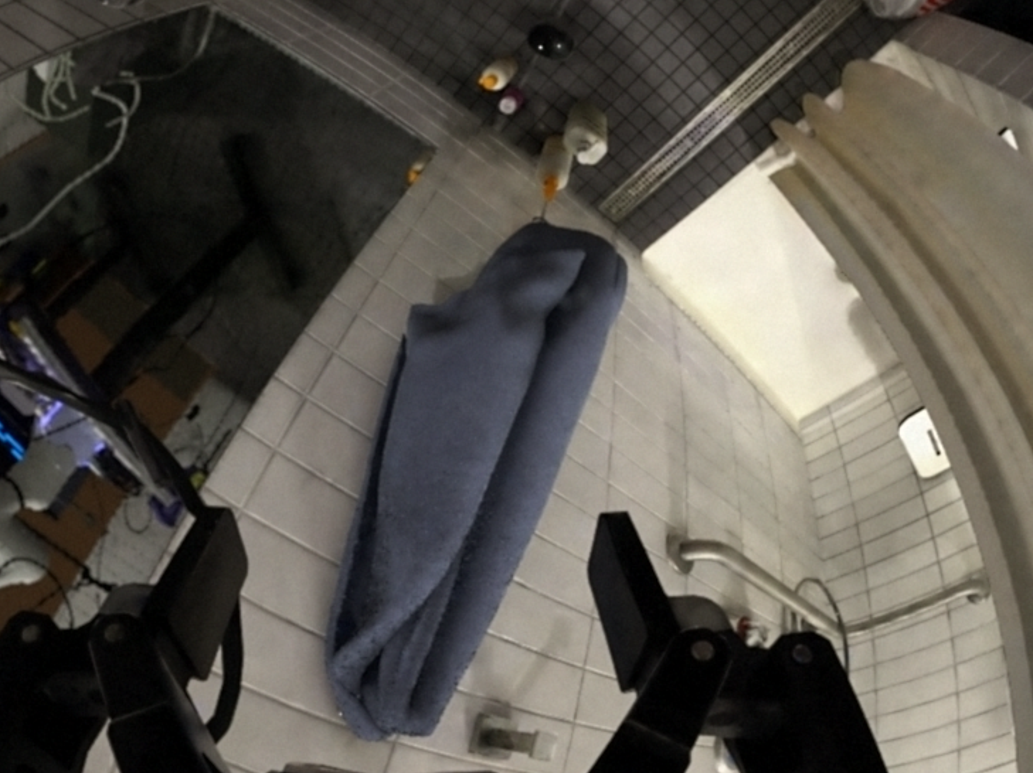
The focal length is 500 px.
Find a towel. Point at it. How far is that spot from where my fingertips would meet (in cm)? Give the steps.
Where the fingertips would meet: at (414, 509), depth ≈ 12.4 cm
Towel: at (527, 360), depth ≈ 52.6 cm
Forward = object depth − fingertip depth = 52.6 − 12.4 = 40.2 cm
Right of the fingertips ≈ 9.6 cm
Down from the fingertips ≈ -3.1 cm
Straight-line distance = √(forward² + right² + down²) = √(40.2² + 9.6² + (-3.1)²) = 41.4 cm
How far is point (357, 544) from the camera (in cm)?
44.1
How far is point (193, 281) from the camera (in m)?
0.513
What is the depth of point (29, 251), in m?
0.404
